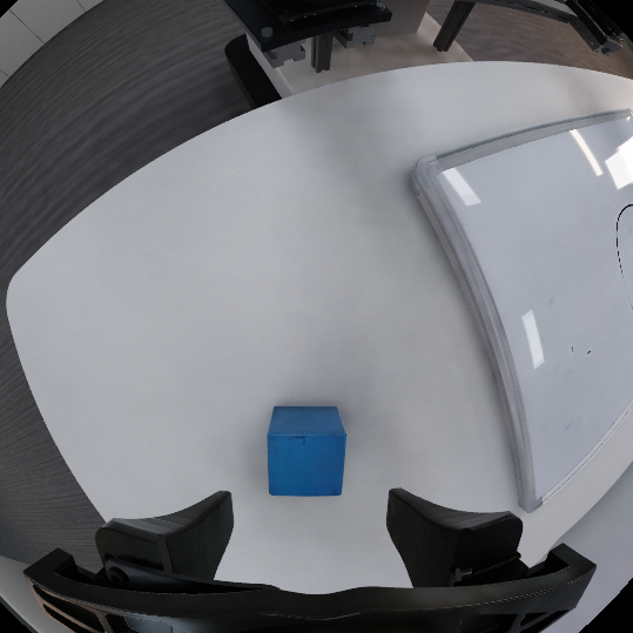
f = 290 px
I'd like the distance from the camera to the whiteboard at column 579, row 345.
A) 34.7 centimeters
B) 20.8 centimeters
B)
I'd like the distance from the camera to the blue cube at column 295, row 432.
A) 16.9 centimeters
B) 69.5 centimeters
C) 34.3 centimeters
A)
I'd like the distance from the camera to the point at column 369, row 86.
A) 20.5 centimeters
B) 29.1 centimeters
A)
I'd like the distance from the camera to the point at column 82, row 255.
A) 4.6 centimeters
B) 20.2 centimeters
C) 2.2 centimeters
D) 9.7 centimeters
B)
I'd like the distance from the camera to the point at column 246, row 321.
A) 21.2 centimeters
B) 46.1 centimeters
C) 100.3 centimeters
A)
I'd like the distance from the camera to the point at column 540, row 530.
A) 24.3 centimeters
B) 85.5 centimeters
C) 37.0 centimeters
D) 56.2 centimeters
A)
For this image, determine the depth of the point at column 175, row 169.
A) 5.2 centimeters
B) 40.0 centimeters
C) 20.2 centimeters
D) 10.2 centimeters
C)
